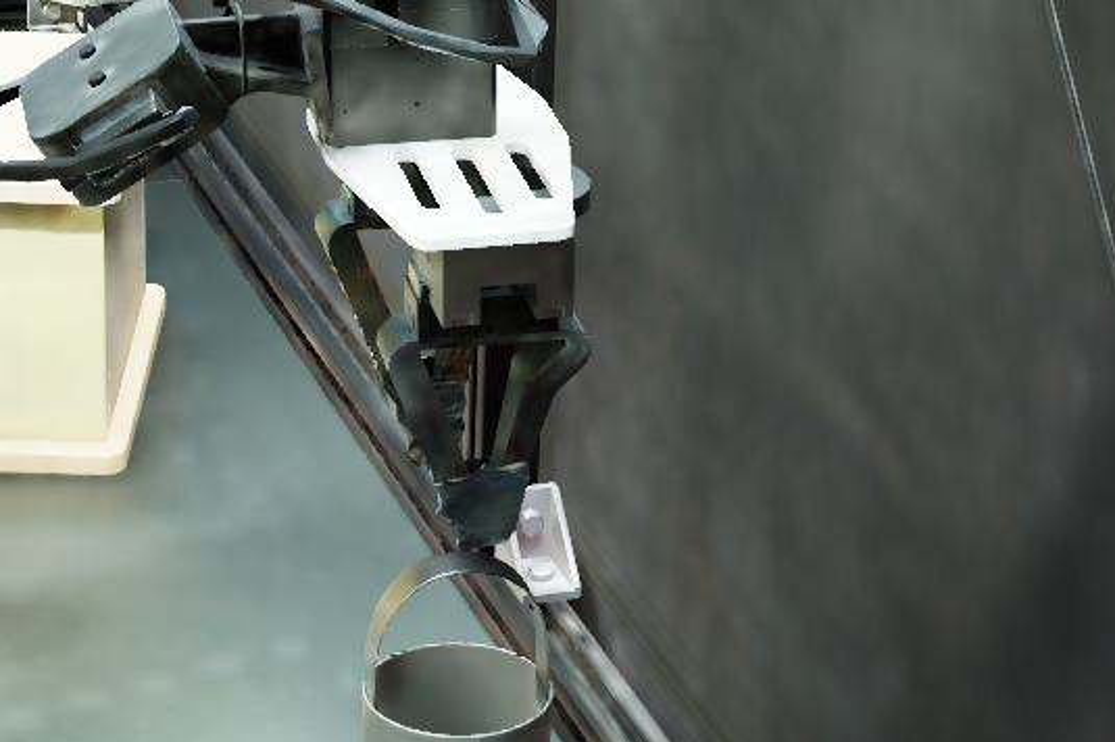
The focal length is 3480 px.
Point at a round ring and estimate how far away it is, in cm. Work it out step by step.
Location: (515, 709)
Endpoints: (365, 650), (548, 650)
Size in pixels = 548 - 365 = 183 px
Physical size ≈ 5.4 cm
Distance from the camera = focal length × physical size / size in pixels = 3480 × 5.4 / 183 = 102.7 cm
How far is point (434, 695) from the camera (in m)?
1.049
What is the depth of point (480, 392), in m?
1.100
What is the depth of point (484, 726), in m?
1.054
